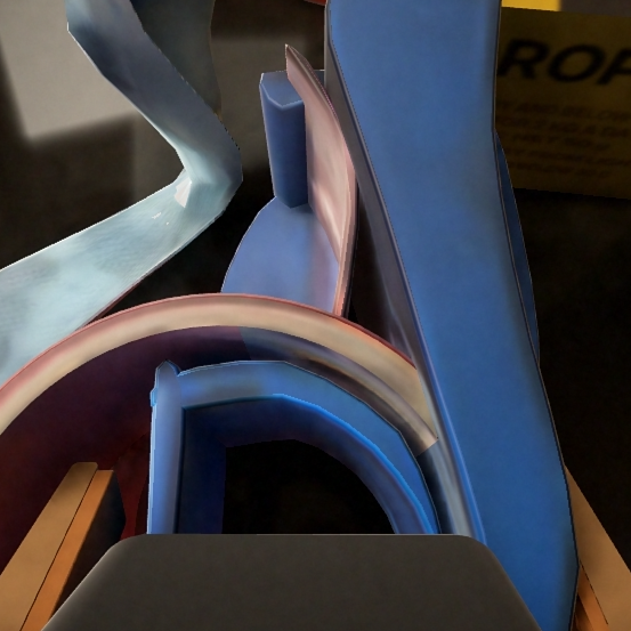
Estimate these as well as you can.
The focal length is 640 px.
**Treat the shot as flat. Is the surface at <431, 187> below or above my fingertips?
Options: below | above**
above

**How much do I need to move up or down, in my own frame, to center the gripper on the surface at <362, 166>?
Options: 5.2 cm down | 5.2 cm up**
5.2 cm up

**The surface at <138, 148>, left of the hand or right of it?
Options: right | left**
left

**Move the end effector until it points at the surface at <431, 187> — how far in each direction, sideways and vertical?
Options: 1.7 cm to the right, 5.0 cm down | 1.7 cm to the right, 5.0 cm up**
1.7 cm to the right, 5.0 cm up

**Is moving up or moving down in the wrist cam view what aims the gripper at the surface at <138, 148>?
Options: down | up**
up

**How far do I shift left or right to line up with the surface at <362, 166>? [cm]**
0.7 cm to the right

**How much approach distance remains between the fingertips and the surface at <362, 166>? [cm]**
1.8 cm

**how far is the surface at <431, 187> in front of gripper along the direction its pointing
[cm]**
1.2 cm

